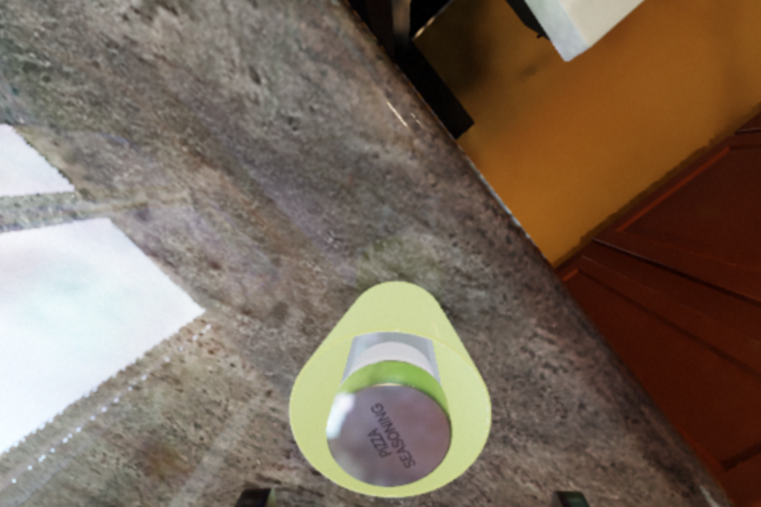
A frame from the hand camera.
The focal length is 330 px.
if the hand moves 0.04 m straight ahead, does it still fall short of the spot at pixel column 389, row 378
No.

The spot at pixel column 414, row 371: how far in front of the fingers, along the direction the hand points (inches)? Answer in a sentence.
The axial distance from the jaws to the spot at pixel column 414, row 371 is 1.2 in.

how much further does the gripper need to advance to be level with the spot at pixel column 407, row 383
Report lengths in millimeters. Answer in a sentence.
The forward offset of the spot at pixel column 407, row 383 from the gripper's fingertips along the gripper's pointing direction is 21 mm.

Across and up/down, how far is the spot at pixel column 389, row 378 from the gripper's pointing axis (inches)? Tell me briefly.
Shift 0.3 in to the left and 0.8 in up.

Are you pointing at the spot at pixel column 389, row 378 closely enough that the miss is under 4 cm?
Yes.

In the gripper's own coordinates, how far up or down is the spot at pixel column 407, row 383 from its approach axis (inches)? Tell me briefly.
The gripper should go 0.7 in up.

